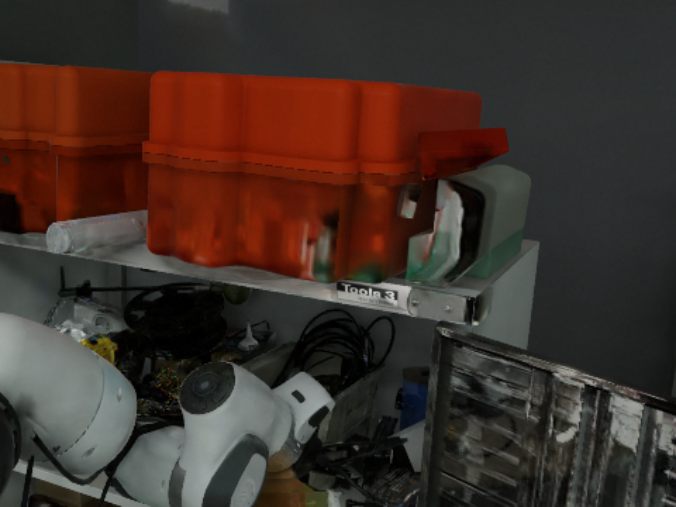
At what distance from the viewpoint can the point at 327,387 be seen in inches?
54.65

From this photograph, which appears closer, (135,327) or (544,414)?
(544,414)

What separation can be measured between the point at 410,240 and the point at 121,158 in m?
0.450

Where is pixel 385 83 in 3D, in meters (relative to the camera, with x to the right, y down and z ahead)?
(0.055, -0.197, 0.898)

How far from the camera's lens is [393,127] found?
90.2 centimetres

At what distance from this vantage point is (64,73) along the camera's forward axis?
1.005 metres

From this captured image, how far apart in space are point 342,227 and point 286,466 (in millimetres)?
306

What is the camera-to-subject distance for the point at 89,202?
3.488 ft

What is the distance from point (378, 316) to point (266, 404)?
2.038 ft

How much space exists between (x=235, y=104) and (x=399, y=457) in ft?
2.075

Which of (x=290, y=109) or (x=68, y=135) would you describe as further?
(x=68, y=135)

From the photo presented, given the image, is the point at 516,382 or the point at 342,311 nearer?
the point at 516,382

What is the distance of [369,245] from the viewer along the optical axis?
932mm

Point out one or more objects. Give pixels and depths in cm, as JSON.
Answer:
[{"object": "grey-green block", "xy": [502, 195], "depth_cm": 101.1}, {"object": "black filament spools", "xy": [188, 321], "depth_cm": 146.1}, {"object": "white roll", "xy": [109, 228], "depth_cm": 104.2}, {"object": "orange case", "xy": [210, 195], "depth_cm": 95.2}]

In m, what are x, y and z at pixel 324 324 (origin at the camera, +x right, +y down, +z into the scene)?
(-0.026, 0.138, 1.502)

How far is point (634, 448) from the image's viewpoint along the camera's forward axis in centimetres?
77.4

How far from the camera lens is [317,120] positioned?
0.893 metres

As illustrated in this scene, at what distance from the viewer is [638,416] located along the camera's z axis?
0.768m
